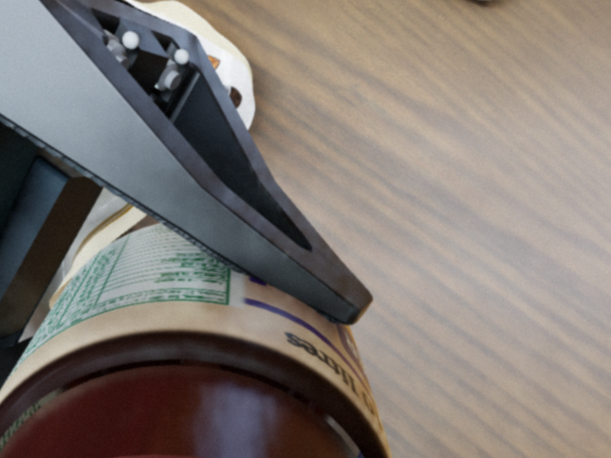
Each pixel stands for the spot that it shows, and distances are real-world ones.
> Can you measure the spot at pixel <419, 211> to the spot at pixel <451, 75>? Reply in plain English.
The segment joining the spot at pixel <419, 211> and the spot at pixel <451, 75> has a length of 0.055 m.
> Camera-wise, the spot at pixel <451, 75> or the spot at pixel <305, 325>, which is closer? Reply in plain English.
Between the spot at pixel <451, 75> and the spot at pixel <305, 325>, the lens is nearest to the spot at pixel <305, 325>.
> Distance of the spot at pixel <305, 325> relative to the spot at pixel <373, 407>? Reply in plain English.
The Euclidean distance from the spot at pixel <373, 407> to the spot at pixel <305, 325> measures 0.016 m.
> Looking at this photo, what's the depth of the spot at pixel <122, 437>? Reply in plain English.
The spot at pixel <122, 437> is at a depth of 0.084 m.
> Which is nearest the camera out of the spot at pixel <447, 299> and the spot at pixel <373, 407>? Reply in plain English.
When the spot at pixel <447, 299> and the spot at pixel <373, 407> are compared by distance to the camera, the closer is the spot at pixel <373, 407>.
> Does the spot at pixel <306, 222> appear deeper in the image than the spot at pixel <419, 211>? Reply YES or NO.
NO
